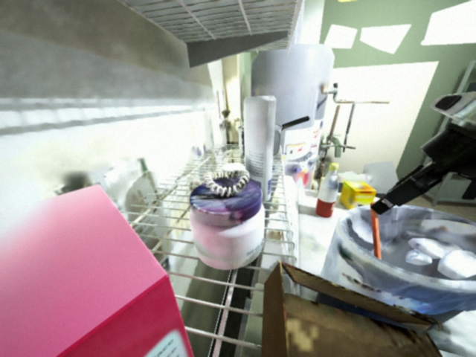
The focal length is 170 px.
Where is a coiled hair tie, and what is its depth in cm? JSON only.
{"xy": [210, 178], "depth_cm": 21.3}
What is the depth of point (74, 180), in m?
0.260
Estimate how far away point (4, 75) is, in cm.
18.7
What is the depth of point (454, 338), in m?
0.372
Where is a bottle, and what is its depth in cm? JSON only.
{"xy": [331, 195], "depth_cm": 70.6}
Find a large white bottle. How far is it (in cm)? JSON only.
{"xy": [257, 134], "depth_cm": 29.5}
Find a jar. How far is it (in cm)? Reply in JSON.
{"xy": [230, 254], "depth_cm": 19.9}
